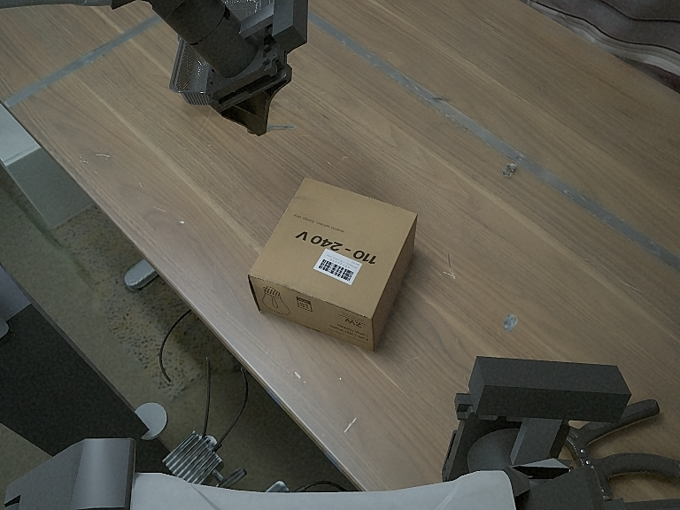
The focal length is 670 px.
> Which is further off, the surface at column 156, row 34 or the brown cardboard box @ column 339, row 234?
the surface at column 156, row 34
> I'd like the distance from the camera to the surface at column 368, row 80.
It's about 1039 millimetres away.
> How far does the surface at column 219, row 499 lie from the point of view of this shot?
293 millimetres.
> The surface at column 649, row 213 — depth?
The camera is 895 millimetres from the surface at column 649, row 213.
